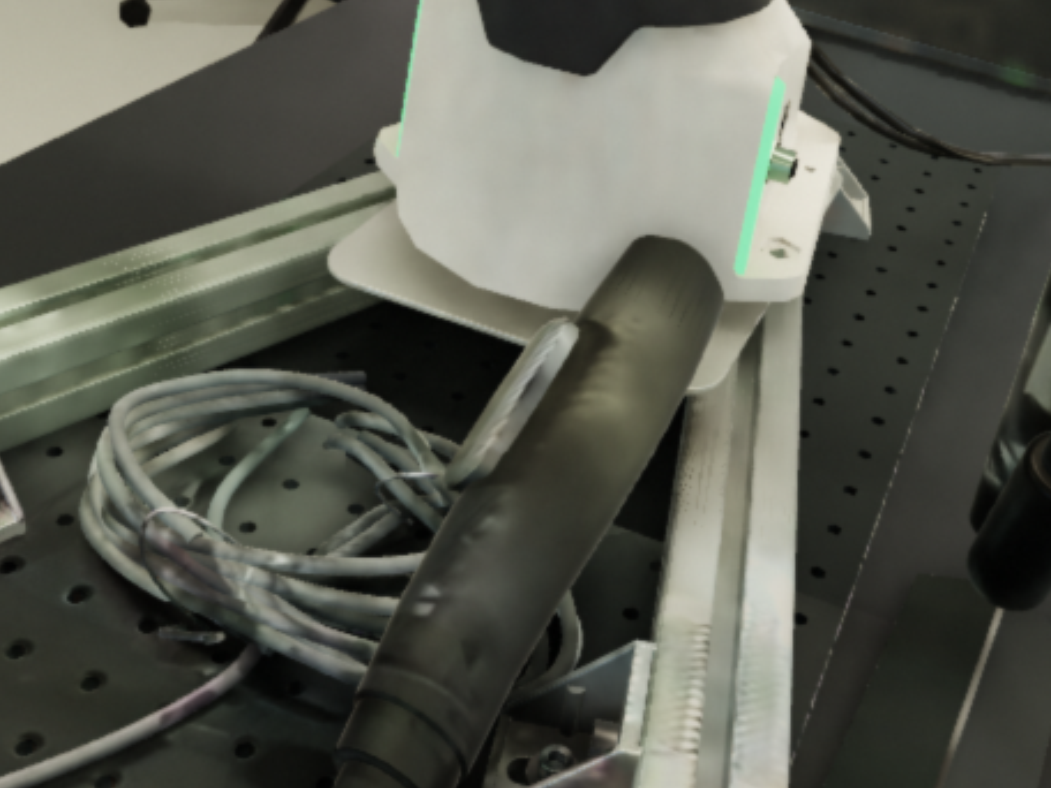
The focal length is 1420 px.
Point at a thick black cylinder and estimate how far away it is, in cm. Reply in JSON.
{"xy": [584, 376], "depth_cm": 44.1}
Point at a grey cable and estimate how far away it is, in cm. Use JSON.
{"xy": [109, 491], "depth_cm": 41.7}
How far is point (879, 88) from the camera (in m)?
0.940
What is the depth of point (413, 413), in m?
0.534
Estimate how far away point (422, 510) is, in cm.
45.6
